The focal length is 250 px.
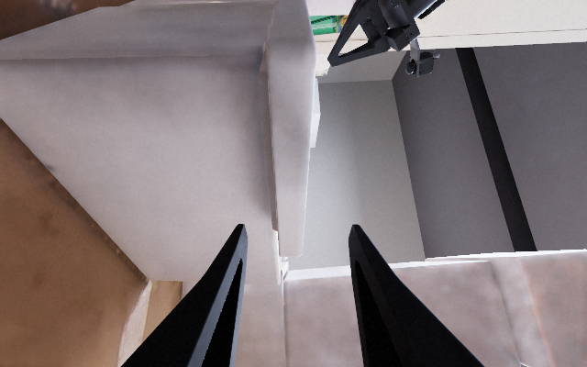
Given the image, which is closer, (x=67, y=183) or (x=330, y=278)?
(x=67, y=183)

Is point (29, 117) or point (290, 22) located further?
point (29, 117)

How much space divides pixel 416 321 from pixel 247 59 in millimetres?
121

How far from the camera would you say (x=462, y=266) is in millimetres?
362

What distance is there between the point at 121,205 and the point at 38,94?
3.49 inches

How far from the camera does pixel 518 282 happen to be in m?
0.319

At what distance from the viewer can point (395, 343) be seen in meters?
0.071

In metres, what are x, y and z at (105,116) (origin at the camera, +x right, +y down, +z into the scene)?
(-0.105, -0.038, 0.137)

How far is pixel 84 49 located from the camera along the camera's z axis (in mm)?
121

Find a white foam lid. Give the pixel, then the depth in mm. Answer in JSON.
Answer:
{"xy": [280, 113], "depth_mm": 96}

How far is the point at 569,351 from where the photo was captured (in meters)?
0.289

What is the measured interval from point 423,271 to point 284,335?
0.735 ft

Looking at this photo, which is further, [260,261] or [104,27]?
[260,261]

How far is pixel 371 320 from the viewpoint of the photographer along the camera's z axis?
0.102 m

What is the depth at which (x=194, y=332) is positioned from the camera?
6.7cm

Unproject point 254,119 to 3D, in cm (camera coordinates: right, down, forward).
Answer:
(-2.2, -3.5, 13.6)

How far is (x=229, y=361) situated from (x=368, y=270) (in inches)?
2.57

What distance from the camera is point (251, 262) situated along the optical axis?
25.0cm
